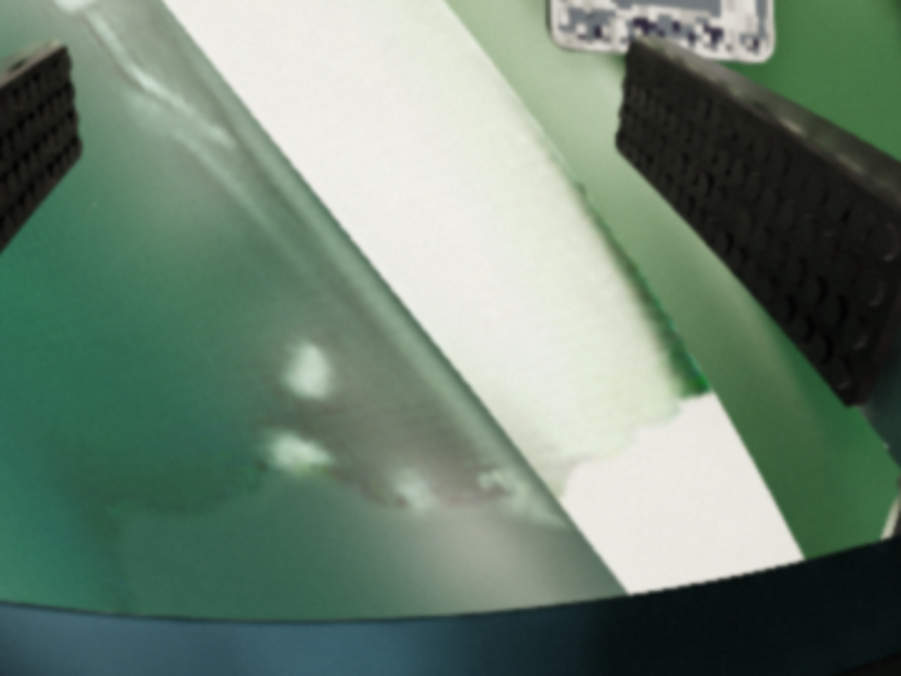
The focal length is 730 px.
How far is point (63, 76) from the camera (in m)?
0.110
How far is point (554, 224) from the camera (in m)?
0.192
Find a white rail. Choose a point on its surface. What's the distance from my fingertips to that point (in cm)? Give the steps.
Where the fingertips would meet: at (347, 67), depth ≈ 13.2 cm
White rail: at (514, 316), depth ≈ 19.5 cm
Forward = object depth − fingertip depth = 19.5 − 13.2 = 6.3 cm
Right of the fingertips ≈ 4.3 cm
Down from the fingertips ≈ 5.3 cm
Straight-line distance = √(forward² + right² + down²) = √(6.3² + 4.3² + 5.3²) = 9.3 cm
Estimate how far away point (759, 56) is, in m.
0.207
